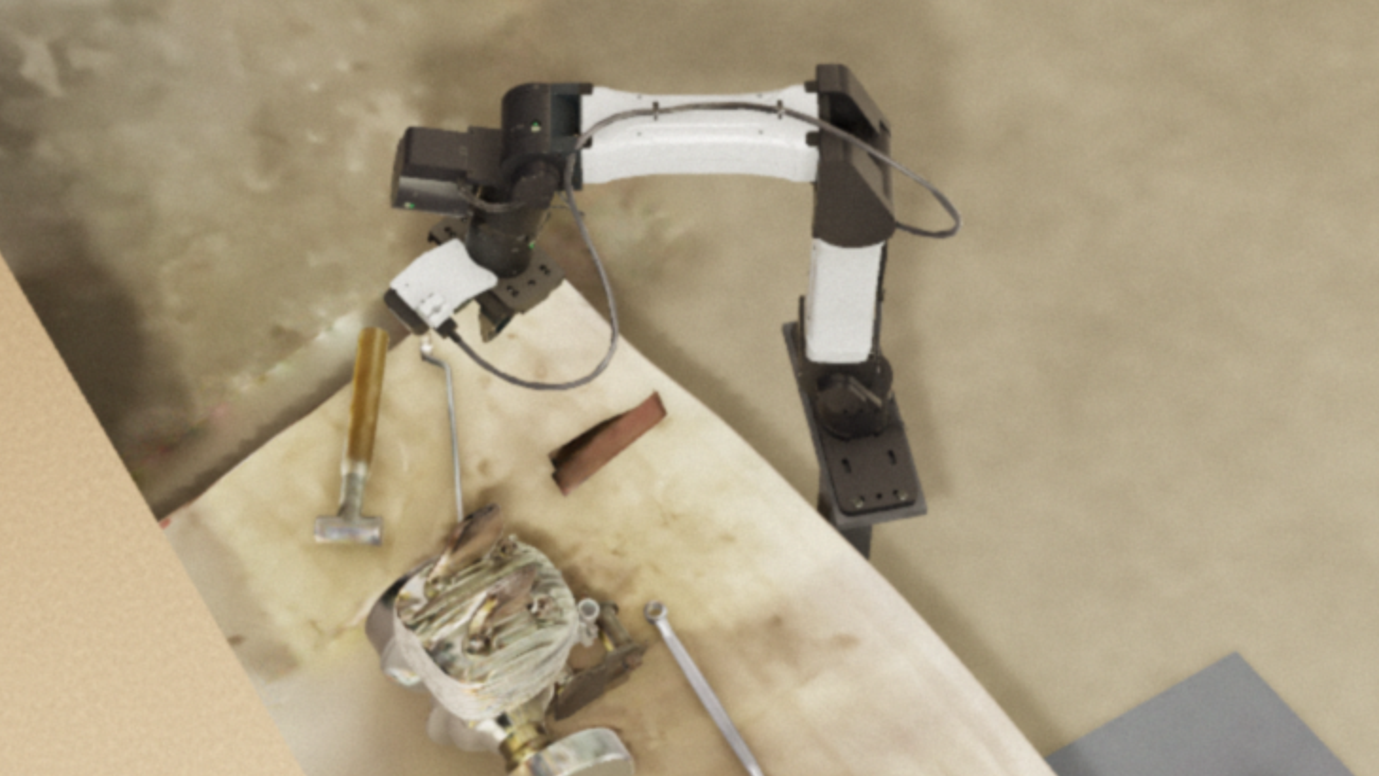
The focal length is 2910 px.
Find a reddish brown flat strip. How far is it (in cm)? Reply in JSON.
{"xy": [579, 457], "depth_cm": 259.4}
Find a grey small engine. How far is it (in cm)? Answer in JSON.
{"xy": [492, 695], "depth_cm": 228.1}
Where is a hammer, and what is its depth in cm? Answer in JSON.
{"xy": [366, 415], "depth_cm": 263.0}
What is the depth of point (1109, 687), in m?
2.811
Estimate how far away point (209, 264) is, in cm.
316.9
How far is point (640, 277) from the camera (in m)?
3.111
